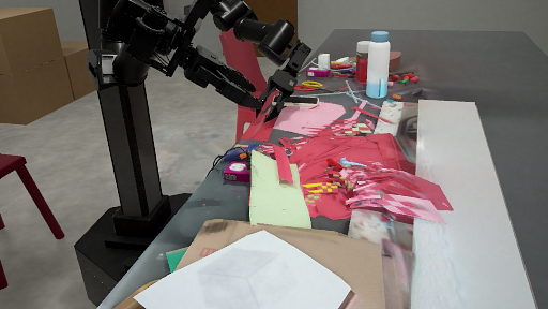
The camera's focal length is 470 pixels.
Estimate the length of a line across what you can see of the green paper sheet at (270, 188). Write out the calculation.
Real span: about 12.8 cm
Edge pixels: (250, 188), (301, 190)
Span in pixels = sqrt((301 - 250)^2 + (190 - 188)^2) = 51 px
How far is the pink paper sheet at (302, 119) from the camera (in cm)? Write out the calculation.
Real span: about 24.3 cm
Edge pixels: (275, 123), (343, 114)
Span in pixels = sqrt((343 - 275)^2 + (123 - 114)^2) = 69 px
Depth = focal length * real span / span in pixels = 470 * 24.3 / 69 = 165.5 cm
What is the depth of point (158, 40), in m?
0.853
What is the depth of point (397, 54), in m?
2.154
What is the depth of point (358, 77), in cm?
194.7
